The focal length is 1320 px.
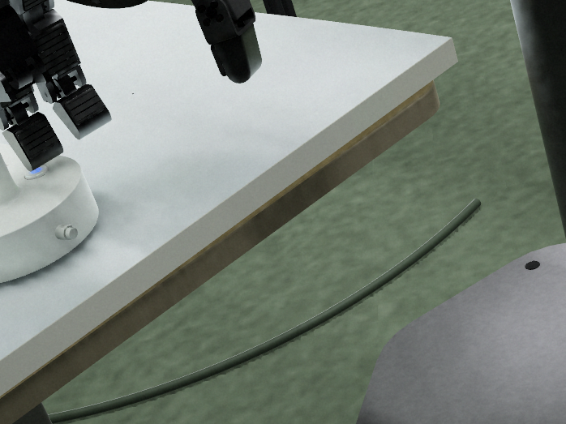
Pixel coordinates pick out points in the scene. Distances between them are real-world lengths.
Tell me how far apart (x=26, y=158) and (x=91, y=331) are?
0.124 m

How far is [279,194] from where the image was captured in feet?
2.560

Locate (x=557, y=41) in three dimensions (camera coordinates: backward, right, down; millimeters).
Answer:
(-653, 136, -84)

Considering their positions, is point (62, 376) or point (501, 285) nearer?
point (62, 376)

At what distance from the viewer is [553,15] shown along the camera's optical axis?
0.646m

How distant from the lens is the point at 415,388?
99.6 cm

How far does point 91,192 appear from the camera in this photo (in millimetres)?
777

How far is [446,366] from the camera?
3.305ft

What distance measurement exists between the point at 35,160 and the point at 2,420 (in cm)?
16.5

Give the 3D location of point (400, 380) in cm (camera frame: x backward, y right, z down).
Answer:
(-101.0, 9.0, 12.9)

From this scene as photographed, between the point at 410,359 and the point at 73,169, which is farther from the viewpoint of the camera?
the point at 410,359

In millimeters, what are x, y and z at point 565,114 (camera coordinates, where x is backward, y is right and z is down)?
(-673, 144, -50)

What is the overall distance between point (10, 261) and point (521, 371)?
0.418 m

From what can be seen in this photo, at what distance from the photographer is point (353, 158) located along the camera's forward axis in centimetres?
81.0

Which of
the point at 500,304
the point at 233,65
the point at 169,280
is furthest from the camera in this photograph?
the point at 500,304

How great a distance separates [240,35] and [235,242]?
143 mm

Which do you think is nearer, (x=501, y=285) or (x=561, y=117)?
(x=561, y=117)

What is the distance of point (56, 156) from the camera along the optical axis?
0.785m

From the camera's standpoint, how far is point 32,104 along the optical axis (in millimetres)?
779

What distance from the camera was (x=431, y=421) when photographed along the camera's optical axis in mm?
958

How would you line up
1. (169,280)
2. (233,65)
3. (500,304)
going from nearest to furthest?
(233,65)
(169,280)
(500,304)

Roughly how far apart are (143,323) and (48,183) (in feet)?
0.341

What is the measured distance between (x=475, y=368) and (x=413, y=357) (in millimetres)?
56
